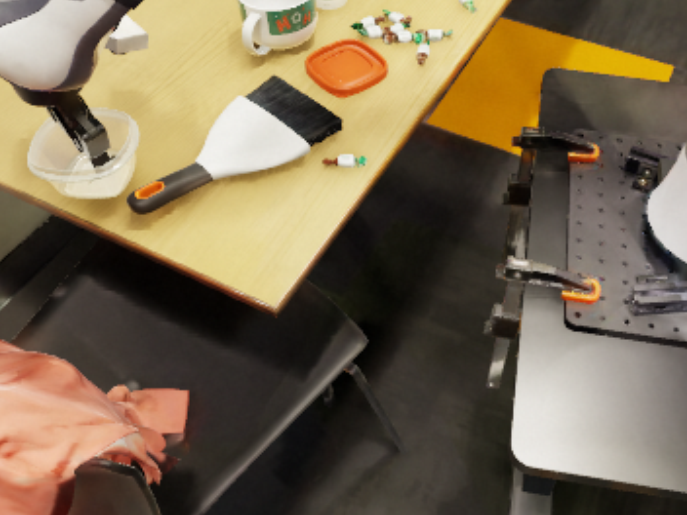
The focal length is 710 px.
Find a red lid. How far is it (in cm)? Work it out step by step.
Pixel: (360, 65)
Edges: (314, 83), (378, 51)
Span in the image = √((378 − 314)² + (83 − 51)²) = 72 px
Actual span ≈ 11.6 cm
Distance from the camera = focal length × actual span ÷ span in the image = 710 × 11.6 ÷ 72 = 114.4 cm
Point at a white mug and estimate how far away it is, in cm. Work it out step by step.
Pixel: (264, 0)
Edges: (240, 15), (315, 3)
Span in the image = √((315 − 240)² + (15 − 3)²) = 76 px
Actual span ≈ 11.4 cm
Distance from the camera = focal length × actual span ÷ span in the image = 710 × 11.4 ÷ 76 = 106.5 cm
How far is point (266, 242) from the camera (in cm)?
87.6
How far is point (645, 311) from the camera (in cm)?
74.1
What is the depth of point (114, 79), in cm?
106.2
